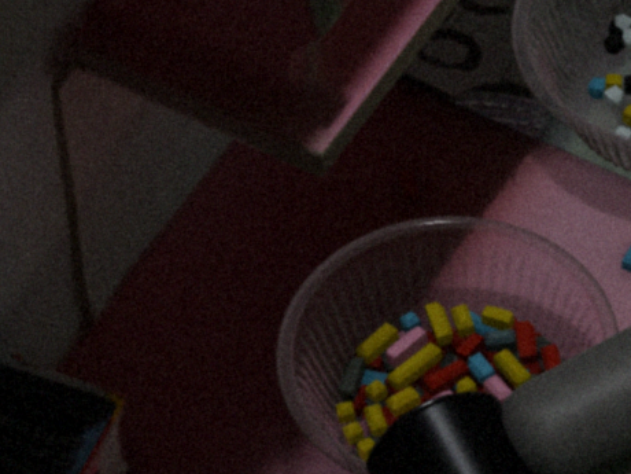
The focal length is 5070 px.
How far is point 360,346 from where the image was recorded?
2485 mm

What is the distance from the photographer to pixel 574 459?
2.133 metres

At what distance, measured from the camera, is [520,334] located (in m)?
2.475

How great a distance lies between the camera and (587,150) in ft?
8.467

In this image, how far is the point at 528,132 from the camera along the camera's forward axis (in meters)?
2.590

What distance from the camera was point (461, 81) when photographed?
8.575 feet

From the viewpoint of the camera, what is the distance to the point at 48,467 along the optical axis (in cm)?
239.5

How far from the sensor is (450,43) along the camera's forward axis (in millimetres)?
2630

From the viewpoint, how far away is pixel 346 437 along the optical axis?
2455mm
